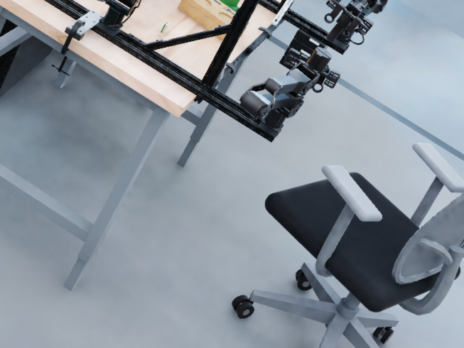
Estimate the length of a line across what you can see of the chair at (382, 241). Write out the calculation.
Actual size: about 69.1 cm
Opposite edges: (265, 203), (460, 267)
Apparent size = sqrt((460 - 265)^2 + (267 - 203)^2) = 205 px
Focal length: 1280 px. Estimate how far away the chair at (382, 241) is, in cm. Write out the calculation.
Distance from the camera = focal length * actual size / apparent size = 1280 * 69.1 / 205 = 431.5 cm
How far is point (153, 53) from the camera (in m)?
4.08
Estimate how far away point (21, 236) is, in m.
4.46
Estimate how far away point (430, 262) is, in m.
4.33
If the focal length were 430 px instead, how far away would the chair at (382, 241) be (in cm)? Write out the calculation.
Distance from the camera = focal length * actual size / apparent size = 430 * 69.1 / 205 = 144.9 cm
